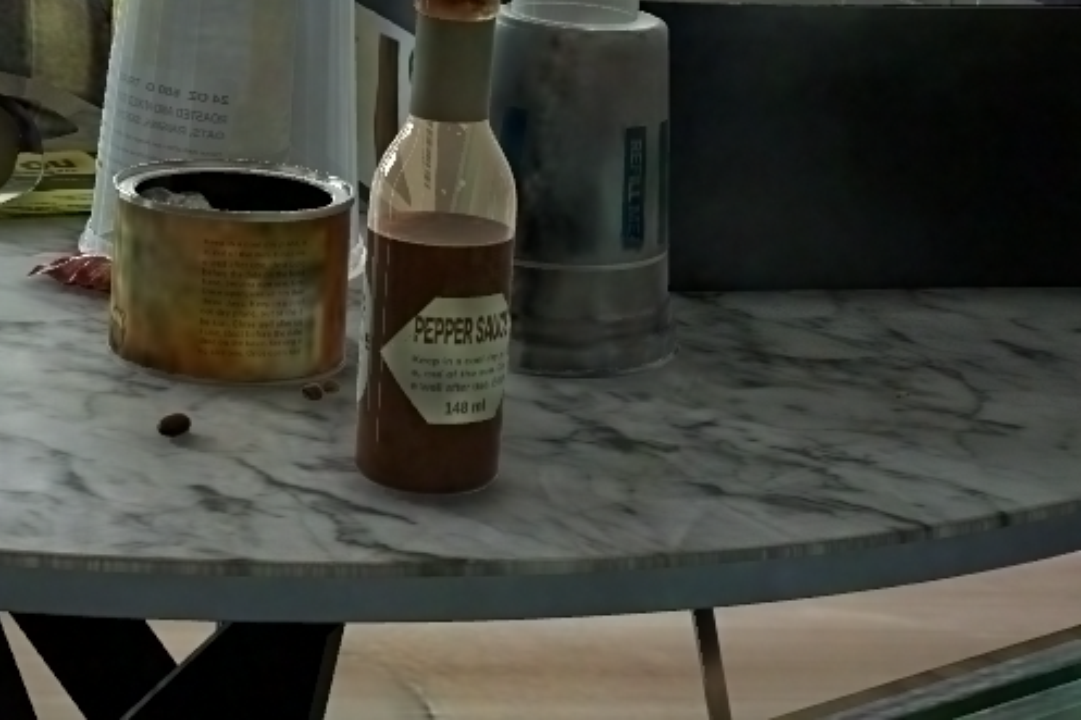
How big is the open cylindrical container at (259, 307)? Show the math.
True span ≈ 8.2 cm
Edges: (111, 268), (347, 277)
Apparent span = √((347 − 111)² + (277 − 268)²) = 236 px
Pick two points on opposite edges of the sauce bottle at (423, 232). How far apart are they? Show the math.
True span ≈ 4.6 cm
Edges: (368, 229), (515, 238)
Apparent span = √((515 − 368)² + (238 − 229)²) = 147 px
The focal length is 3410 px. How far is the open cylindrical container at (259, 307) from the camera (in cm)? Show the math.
Distance = focal length × true span ÷ apparent span = 3410 × 8.2 ÷ 236 = 118.5 cm
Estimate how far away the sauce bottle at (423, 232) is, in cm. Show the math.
Distance = focal length × true span ÷ apparent span = 3410 × 4.6 ÷ 147 = 106.7 cm
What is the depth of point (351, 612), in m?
1.005
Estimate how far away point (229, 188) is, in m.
1.240
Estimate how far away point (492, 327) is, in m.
1.059
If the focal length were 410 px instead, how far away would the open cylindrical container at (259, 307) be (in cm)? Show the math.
Distance = focal length × true span ÷ apparent span = 410 × 8.2 ÷ 236 = 14.2 cm
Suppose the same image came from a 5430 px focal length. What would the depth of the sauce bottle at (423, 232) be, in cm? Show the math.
Distance = focal length × true span ÷ apparent span = 5430 × 4.6 ÷ 147 = 169.9 cm
